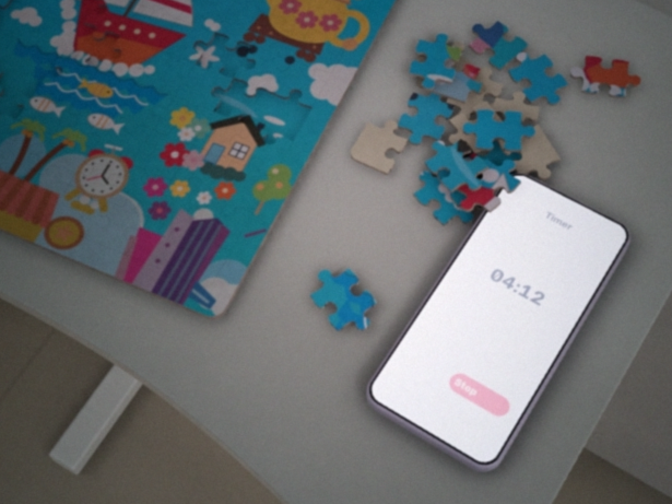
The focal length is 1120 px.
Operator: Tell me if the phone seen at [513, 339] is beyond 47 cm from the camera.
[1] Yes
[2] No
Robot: [1]
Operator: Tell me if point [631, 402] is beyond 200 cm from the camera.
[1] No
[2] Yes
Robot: [1]
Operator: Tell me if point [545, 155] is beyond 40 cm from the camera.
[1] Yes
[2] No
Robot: [1]
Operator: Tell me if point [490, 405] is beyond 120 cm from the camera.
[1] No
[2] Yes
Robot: [1]
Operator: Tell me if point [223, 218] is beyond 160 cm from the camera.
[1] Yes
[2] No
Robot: [2]
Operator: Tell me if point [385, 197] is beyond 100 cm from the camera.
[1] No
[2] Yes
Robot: [1]
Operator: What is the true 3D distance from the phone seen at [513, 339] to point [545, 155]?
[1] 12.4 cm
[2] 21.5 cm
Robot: [1]
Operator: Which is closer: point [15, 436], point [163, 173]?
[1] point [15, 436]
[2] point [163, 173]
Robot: [2]
